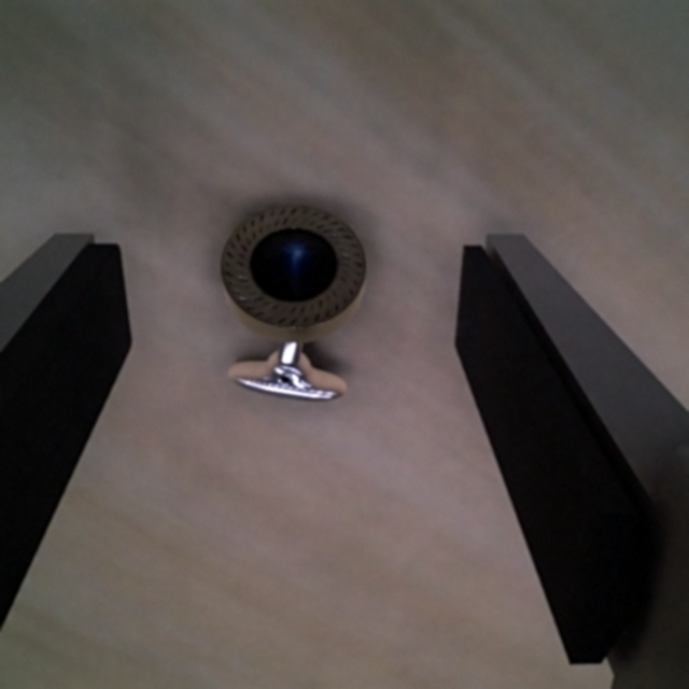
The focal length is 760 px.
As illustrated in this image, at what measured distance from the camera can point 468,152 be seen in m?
0.10

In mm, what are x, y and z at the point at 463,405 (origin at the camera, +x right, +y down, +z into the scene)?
(18, 9, 115)

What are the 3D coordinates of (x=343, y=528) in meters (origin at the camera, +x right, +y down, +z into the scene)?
(0.000, 0.030, 0.125)

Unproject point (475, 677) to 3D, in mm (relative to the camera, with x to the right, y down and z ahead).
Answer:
(24, 62, 142)

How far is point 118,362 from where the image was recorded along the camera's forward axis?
0.261 ft

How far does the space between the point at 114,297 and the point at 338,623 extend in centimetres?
8.1

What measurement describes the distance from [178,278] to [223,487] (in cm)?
3.6

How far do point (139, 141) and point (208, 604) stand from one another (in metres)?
0.08

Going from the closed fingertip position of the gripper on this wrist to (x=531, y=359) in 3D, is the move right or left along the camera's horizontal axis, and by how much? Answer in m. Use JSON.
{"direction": "right", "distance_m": 0.020}

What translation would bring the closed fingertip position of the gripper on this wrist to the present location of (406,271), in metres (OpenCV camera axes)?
(0.014, -0.004, 0.020)

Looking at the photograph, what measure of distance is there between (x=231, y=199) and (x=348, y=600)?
0.07m

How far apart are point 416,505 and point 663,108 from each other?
0.223ft

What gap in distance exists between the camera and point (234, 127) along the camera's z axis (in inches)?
3.73

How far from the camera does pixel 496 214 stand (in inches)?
3.98

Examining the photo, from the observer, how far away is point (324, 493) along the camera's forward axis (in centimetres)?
12.1

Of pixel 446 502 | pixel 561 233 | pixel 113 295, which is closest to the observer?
pixel 113 295

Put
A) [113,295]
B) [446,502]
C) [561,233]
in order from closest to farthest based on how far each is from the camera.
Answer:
[113,295]
[561,233]
[446,502]

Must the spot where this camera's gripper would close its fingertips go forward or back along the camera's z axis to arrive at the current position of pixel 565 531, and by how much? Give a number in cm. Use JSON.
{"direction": "back", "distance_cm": 3.6}

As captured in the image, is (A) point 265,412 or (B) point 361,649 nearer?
(A) point 265,412

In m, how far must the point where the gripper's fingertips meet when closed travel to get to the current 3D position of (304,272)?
0.008

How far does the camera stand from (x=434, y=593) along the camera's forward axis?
0.13m

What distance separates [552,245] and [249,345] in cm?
4.4

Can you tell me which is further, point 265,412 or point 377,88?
point 265,412

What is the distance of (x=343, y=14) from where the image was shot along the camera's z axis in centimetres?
8.9

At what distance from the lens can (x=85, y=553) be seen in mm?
125

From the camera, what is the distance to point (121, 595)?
0.13 metres

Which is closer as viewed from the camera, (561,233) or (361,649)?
(561,233)
